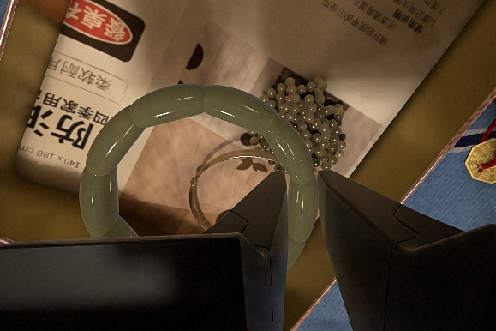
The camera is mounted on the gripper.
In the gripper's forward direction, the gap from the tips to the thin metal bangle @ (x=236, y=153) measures 58 mm.
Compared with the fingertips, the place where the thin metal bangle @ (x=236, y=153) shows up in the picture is higher.
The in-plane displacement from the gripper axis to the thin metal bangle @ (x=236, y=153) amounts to 23 mm left and 11 mm down.
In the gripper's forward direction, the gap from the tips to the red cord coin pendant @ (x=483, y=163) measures 71 mm.
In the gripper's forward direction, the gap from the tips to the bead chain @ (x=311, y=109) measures 60 mm.
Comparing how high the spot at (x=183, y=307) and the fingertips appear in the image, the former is lower.
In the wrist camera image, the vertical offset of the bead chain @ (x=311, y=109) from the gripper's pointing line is 9 mm up.
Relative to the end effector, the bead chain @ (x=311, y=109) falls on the right.
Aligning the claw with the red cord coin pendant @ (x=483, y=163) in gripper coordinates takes 102 mm right and 22 mm down.
